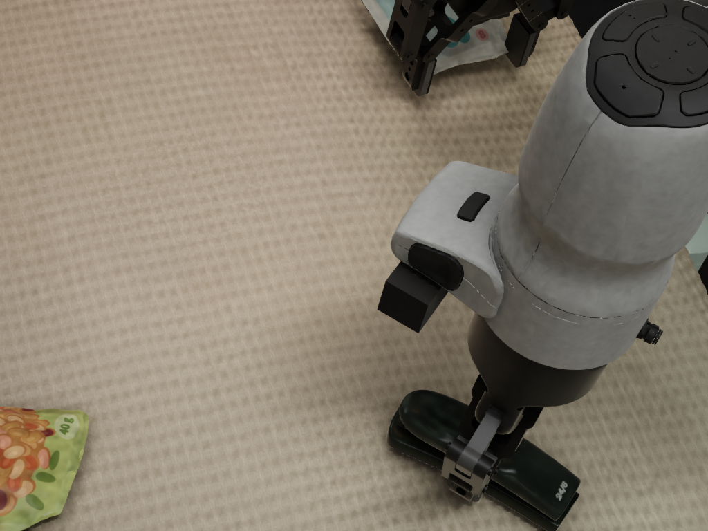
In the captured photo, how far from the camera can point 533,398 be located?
738 millimetres

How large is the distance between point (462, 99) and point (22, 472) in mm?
444

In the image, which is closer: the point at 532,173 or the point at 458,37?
the point at 532,173

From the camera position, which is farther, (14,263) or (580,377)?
(14,263)

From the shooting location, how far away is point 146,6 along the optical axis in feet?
3.51

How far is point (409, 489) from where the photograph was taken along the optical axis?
2.818ft

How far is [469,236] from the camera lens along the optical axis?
0.70 metres

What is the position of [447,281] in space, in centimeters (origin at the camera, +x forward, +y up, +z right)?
(71.3, -0.8, 4.7)

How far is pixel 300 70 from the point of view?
1.06m

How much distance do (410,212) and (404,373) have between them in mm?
209

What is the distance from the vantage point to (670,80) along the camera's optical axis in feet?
1.92

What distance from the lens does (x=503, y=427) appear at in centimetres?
75.6

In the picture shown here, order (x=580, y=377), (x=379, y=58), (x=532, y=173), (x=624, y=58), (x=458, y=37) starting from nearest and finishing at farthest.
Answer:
1. (x=624, y=58)
2. (x=532, y=173)
3. (x=580, y=377)
4. (x=458, y=37)
5. (x=379, y=58)

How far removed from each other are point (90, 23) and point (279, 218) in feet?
0.72

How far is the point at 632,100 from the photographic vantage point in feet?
1.91

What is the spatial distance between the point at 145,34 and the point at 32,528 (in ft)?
1.33

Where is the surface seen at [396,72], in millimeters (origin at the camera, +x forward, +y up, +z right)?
(1070, 144, 32)

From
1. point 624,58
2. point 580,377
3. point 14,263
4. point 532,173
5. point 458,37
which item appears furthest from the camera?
point 458,37

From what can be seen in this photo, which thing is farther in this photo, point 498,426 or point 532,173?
point 498,426

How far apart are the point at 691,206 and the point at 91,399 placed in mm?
406

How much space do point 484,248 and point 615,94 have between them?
0.13 metres

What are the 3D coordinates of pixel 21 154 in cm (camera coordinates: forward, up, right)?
(96.6, 7.5, -22.5)

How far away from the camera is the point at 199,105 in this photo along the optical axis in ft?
3.34
